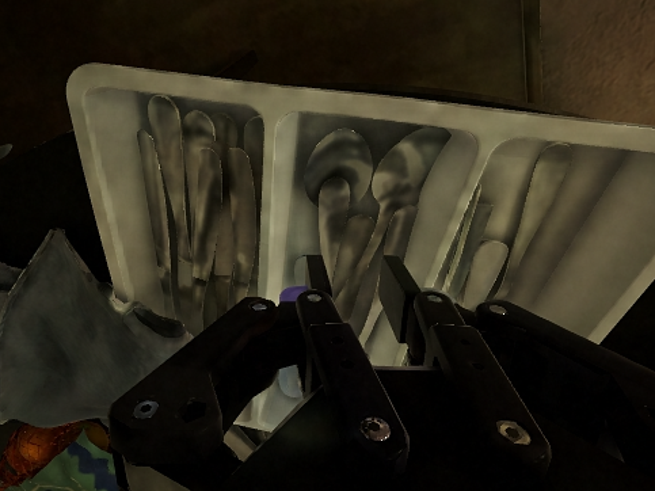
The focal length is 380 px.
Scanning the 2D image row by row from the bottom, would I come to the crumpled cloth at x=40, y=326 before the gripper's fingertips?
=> yes
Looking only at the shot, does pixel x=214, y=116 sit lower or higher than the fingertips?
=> higher
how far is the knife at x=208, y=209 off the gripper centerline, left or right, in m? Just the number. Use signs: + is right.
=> -0.08
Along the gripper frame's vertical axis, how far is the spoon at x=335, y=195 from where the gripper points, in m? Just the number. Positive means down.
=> -0.02
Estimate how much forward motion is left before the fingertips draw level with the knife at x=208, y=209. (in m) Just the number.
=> 0.07
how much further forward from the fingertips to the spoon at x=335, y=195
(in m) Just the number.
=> 0.06
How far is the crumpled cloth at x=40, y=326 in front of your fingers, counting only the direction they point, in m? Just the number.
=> 0.09
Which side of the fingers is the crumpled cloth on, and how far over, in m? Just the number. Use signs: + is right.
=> -0.22
